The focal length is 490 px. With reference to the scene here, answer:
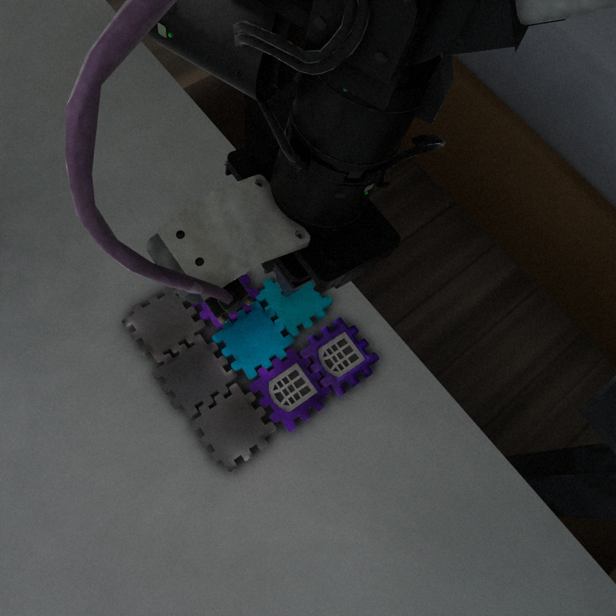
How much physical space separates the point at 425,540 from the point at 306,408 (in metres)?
0.13

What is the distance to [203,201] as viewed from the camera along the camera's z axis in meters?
0.28

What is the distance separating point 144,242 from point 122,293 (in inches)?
1.93

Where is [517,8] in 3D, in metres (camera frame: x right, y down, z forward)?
(0.059, -0.085, 0.140)

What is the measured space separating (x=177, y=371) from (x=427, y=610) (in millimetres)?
249

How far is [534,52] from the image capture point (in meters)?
0.96

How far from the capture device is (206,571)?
1.112 ft

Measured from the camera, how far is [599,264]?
1.11 m

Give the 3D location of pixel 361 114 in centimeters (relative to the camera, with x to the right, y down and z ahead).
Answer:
(2.3, -8.2, 20.8)

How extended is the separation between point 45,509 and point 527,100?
110.0cm

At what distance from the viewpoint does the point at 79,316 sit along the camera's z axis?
390 mm

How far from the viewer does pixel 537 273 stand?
1.28 m

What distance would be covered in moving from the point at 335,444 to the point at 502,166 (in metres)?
1.00

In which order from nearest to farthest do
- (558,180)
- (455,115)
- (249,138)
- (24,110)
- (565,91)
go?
(24,110) < (249,138) < (565,91) < (558,180) < (455,115)

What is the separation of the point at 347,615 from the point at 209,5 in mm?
370

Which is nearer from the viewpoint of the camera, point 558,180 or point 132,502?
point 132,502

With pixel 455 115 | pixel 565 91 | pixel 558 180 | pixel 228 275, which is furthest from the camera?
pixel 455 115

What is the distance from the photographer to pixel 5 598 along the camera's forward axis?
0.32m

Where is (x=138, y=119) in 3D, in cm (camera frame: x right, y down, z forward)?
(-15.9, -17.6, 46.0)

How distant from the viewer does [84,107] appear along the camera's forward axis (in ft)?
0.31

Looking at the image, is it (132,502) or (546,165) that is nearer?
(132,502)

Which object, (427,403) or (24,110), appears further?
(24,110)

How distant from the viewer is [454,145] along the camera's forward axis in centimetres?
125.0
